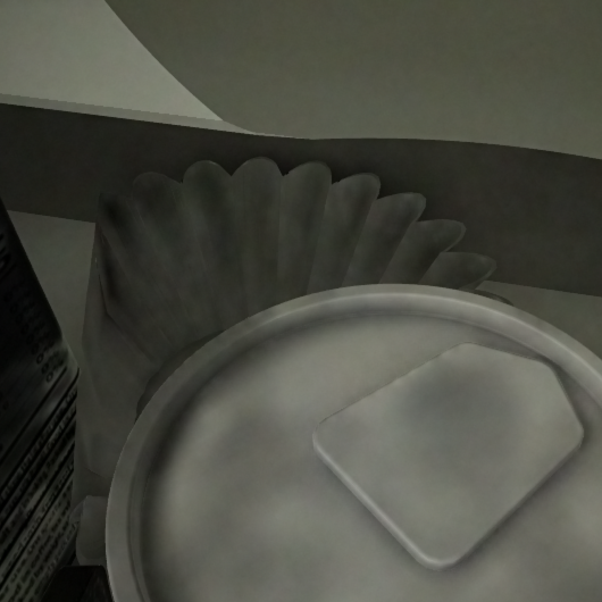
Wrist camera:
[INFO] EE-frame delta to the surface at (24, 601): left 0.12 metres / down 0.10 metres / forward 0.08 metres
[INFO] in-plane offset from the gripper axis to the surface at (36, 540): left 0.12 metres / down 0.08 metres
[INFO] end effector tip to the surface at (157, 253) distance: 0.25 metres
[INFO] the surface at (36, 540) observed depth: 0.25 metres
